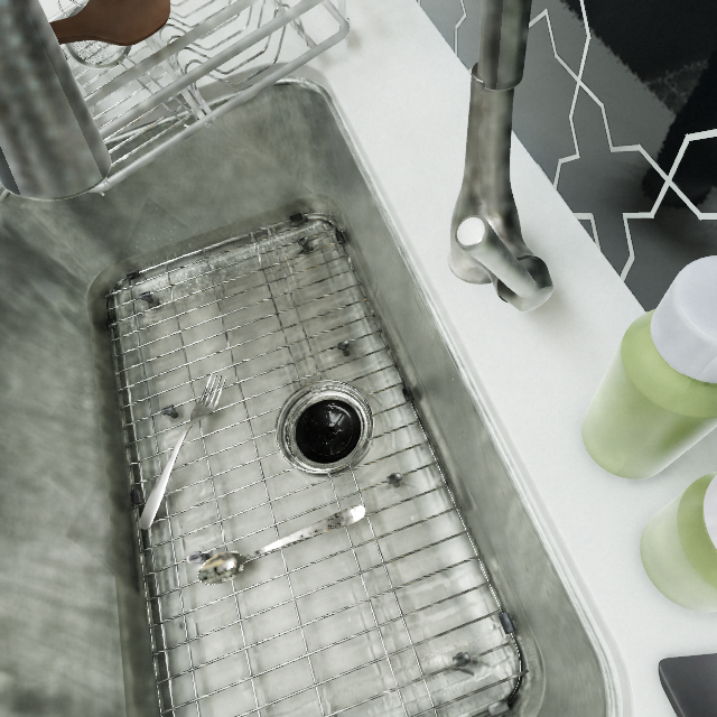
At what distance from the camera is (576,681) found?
0.384 metres

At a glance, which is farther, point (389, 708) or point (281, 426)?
point (281, 426)

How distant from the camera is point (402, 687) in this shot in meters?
0.506

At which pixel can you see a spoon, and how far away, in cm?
[221, 574], 57.4 cm

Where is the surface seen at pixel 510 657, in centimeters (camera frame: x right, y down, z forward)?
(14.8, 29.0, 51.8)

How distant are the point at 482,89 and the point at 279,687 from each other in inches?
22.10

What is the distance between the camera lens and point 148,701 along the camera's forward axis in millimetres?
535

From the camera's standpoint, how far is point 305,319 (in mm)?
746

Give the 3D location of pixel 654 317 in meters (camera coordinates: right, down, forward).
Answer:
(0.138, -0.019, 0.248)

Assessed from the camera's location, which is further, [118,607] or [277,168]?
[277,168]

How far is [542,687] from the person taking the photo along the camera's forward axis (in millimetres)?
481

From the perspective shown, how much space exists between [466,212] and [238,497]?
1.433ft

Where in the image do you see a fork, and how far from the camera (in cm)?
(147, 522), 61.5 cm

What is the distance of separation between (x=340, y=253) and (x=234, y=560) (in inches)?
17.23

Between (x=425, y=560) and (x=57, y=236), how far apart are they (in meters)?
0.615

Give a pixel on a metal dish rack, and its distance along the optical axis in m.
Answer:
[177,46], 0.482 m

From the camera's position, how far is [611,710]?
31.7cm

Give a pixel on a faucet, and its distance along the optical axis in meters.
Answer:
(519, 279), 0.310 meters

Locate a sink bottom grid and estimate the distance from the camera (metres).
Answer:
[494, 709], 0.487 metres

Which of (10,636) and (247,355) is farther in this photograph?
(247,355)

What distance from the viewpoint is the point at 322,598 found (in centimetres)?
57.6

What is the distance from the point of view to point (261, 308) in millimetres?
765
